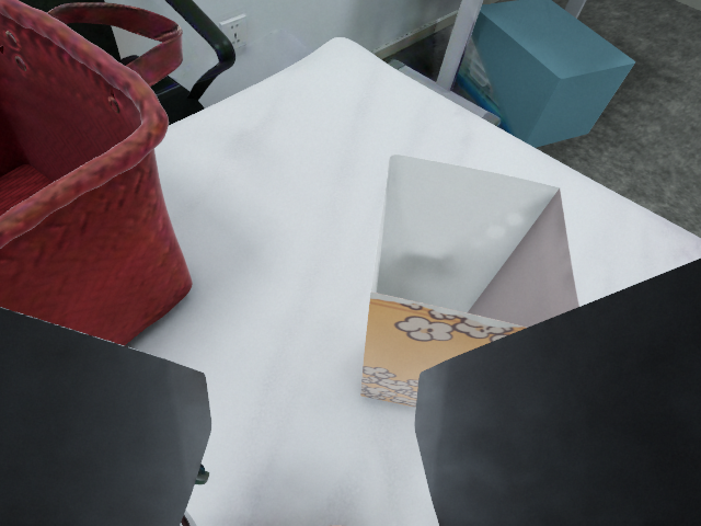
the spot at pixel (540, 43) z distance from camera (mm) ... 1576
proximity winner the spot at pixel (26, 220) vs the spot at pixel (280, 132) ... spot at pixel (26, 220)
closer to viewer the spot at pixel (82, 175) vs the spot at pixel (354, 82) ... spot at pixel (82, 175)
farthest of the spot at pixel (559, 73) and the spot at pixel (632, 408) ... spot at pixel (559, 73)
